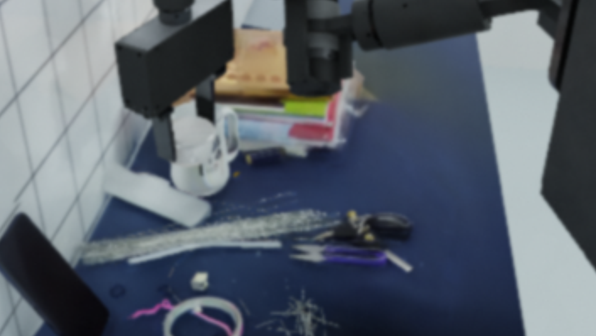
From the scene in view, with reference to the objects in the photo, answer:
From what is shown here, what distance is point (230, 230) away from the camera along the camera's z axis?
1.060 meters

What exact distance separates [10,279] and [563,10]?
0.580 metres

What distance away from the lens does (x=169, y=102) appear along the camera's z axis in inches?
35.04

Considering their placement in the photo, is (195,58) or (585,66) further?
(195,58)

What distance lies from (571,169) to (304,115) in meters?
0.571

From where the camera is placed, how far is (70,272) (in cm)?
88.6

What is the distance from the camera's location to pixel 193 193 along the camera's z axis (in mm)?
1121

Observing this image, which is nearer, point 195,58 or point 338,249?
point 195,58

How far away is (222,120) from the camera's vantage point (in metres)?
1.089

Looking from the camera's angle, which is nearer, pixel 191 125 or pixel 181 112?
pixel 191 125

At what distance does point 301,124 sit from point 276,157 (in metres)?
0.068

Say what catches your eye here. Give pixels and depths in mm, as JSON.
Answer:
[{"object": "white elongated slab", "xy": [166, 206], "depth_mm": 1098}, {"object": "black phone", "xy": [66, 316], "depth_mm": 855}]

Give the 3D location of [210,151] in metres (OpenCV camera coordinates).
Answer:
(-0.107, -0.021, 0.973)

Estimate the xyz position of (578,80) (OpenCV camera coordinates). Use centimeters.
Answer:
(21.5, -6.8, 62.5)

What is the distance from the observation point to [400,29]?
91.5 cm

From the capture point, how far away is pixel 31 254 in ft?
2.756

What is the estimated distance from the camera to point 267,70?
1232 mm

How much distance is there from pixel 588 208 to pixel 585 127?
2.46 inches
